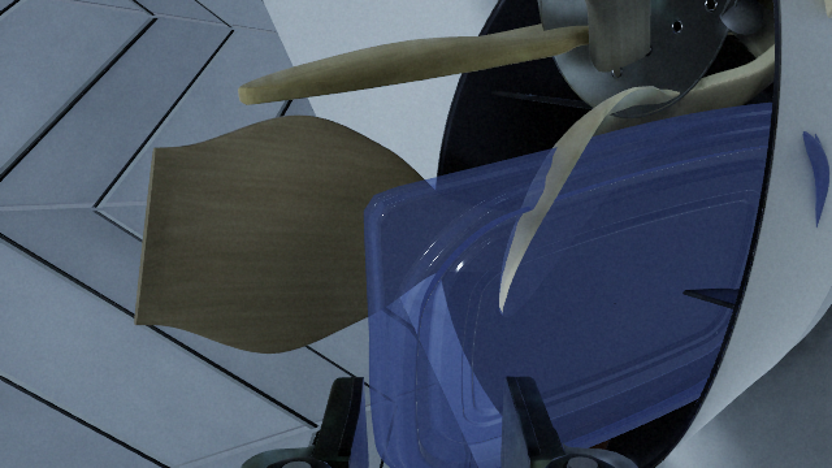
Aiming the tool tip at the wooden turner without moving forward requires 4.5 cm to the left and 2.9 cm up.
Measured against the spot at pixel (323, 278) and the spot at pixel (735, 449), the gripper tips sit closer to the spot at pixel (323, 278).
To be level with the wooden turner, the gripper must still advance 5.2 cm.
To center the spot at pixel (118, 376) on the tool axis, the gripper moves 14.8 cm to the left and 7.3 cm down.
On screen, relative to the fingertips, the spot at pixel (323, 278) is higher.
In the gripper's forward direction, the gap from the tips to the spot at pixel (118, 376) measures 20.1 cm.
